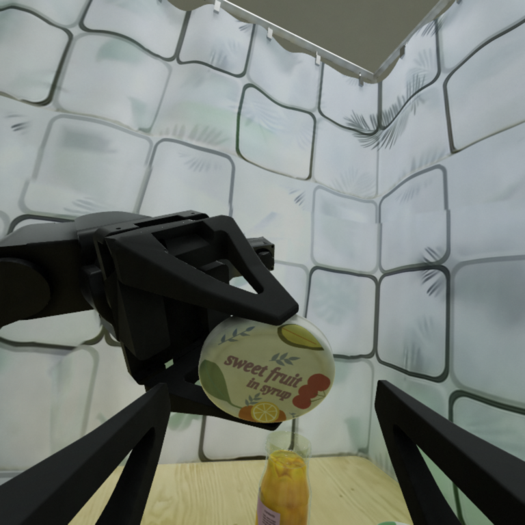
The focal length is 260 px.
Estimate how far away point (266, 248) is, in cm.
22.6
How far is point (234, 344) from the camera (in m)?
0.106
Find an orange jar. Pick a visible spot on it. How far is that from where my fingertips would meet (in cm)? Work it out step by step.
Where the fingertips would meet: pixel (271, 393), depth ~ 10.5 cm
Orange jar: pixel (286, 454), depth ~ 29.2 cm
Ahead = object depth - fingertip depth = 29.2 - 10.5 = 18.7 cm
Right of the fingertips ~ 2.3 cm
Down from the fingertips ~ 16.0 cm
Distance = sqrt(ahead**2 + right**2 + down**2) = sqrt(18.7**2 + 2.3**2 + 16.0**2) = 24.7 cm
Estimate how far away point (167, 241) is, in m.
0.131
